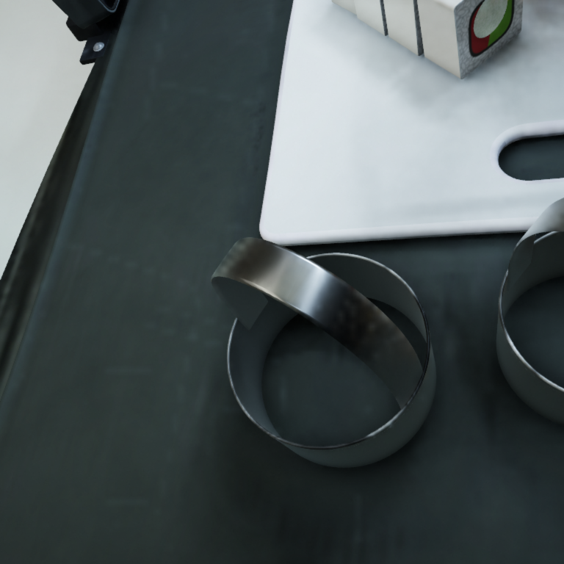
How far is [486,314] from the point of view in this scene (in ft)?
0.65

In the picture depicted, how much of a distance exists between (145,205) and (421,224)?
13.4 cm

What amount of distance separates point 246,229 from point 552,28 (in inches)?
6.12

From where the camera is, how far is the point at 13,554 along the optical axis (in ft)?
0.69

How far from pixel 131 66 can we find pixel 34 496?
237mm

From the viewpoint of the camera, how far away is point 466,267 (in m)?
0.21

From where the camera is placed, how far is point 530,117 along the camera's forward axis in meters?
0.22

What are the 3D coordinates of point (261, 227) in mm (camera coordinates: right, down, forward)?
(-9, -23, 234)

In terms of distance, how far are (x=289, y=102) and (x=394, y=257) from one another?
96mm

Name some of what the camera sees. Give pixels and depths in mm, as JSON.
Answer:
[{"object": "round metal container", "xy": [241, 280], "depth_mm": 137}]

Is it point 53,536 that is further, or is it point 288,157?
point 288,157

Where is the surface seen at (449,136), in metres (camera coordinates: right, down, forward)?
(0.068, -0.059, 0.226)

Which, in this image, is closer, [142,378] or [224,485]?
[224,485]

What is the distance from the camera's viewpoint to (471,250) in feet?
0.69

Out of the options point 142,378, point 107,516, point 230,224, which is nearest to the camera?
point 107,516

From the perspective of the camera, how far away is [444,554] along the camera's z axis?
167 millimetres

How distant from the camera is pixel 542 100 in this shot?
0.724ft

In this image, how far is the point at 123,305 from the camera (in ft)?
0.81
